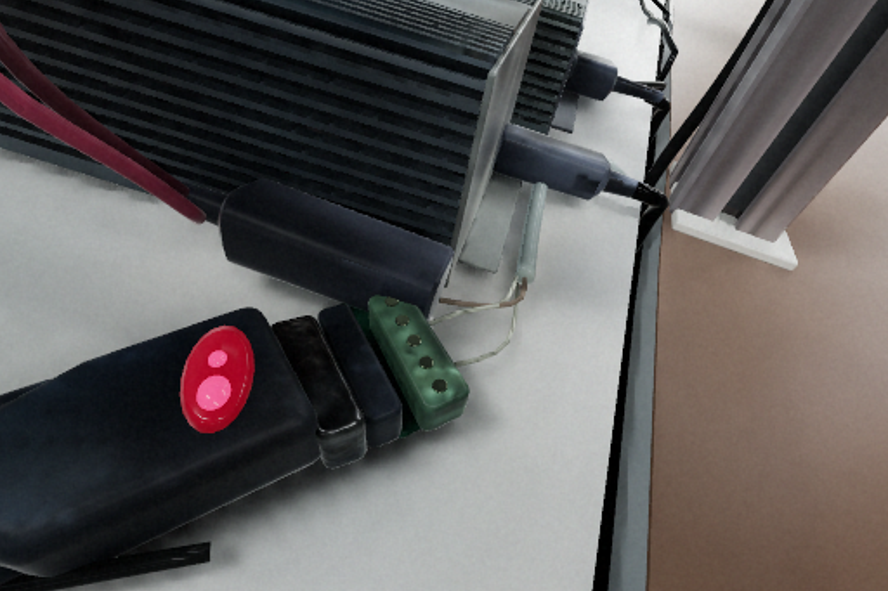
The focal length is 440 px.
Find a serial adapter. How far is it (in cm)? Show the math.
Pixel: (202, 390)
Edges: (79, 364), (150, 540)
Size in the image = sqrt((150 - 79)^2 + (540 - 364)^2) = 190 px
Physical size: about 2.9 cm
Depth = focal length * physical size / size in the image = 440 * 2.9 / 190 = 6.7 cm
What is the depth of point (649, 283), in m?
0.15
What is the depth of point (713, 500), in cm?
9.1
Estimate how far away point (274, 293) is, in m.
0.11
